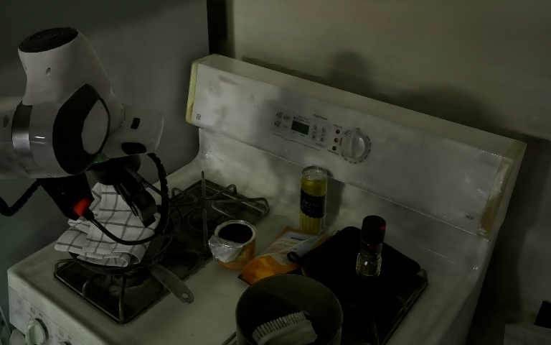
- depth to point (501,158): 918 mm
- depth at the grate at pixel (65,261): 1040 mm
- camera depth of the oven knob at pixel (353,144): 1056 mm
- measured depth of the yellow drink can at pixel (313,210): 1125 mm
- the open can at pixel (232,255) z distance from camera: 1036 mm
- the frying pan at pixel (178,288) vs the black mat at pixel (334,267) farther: the black mat
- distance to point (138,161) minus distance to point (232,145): -569 mm
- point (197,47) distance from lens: 1327 mm
